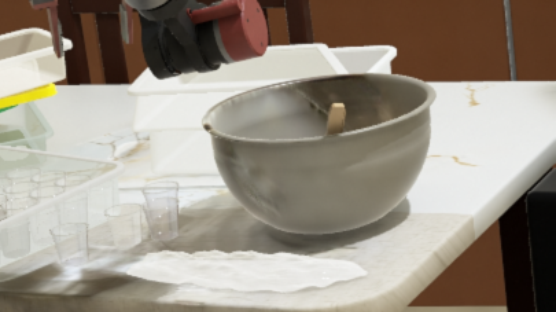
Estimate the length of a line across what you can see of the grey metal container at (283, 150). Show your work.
Actual span ≈ 23.1 cm
Edge pixels: (217, 168), (429, 141)
Span in pixels = √((429 − 217)² + (168 − 141)²) = 214 px
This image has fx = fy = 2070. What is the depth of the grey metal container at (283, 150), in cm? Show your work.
Distance = focal length × actual span / span in pixels = 2070 × 23.1 / 214 = 223.4 cm
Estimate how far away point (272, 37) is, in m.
3.898
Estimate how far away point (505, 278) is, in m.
2.719
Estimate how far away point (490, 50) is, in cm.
374.9
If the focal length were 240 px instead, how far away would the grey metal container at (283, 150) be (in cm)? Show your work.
Distance = focal length × actual span / span in pixels = 240 × 23.1 / 214 = 25.9 cm
